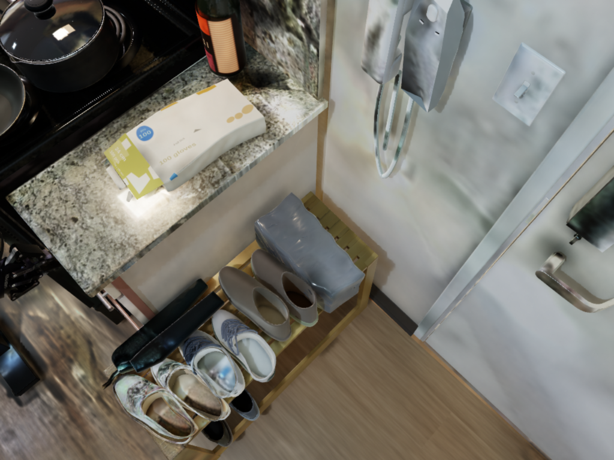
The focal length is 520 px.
The distance separating the taupe shoe at x=240, y=287 and the spot at pixel x=534, y=380 is roughly 0.78 meters.
The z-distance from the camera to the black umbrella at x=177, y=337 is 1.22 meters.
The estimated depth of the pale shoe at x=149, y=411 from the camera is 1.21 meters.
From the camera's viewpoint, the farther of the spot at pixel x=533, y=206 and the spot at pixel x=423, y=247 is the spot at pixel x=423, y=247.
The range from the camera to the silver-grey package at x=315, y=256 is 1.23 meters.
Measured from the camera, the taupe shoe at x=240, y=287 is 1.24 meters away.
Of the spot at pixel x=534, y=380 and the spot at pixel x=5, y=100, nearest the camera position is the spot at pixel x=5, y=100.
Straight-line distance, the pale shoe at x=149, y=411 to the black umbrella at x=177, y=337: 0.18 meters.
